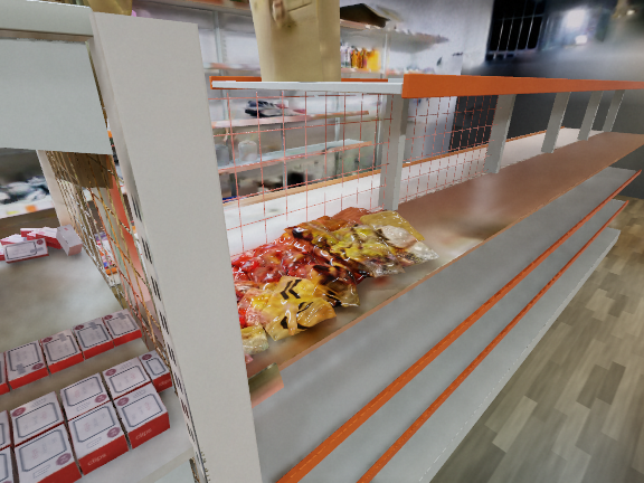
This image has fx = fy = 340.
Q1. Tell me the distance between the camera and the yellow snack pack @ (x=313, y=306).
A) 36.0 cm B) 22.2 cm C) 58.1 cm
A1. C

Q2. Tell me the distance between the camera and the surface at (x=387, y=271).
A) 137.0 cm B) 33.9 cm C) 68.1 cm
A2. C

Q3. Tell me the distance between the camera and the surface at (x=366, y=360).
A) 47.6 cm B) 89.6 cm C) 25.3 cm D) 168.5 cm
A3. B

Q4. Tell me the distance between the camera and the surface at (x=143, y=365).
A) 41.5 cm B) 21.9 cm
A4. A

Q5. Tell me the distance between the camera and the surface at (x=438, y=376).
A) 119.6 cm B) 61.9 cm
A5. A

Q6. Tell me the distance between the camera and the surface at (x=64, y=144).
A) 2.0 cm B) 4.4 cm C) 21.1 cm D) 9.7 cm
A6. C

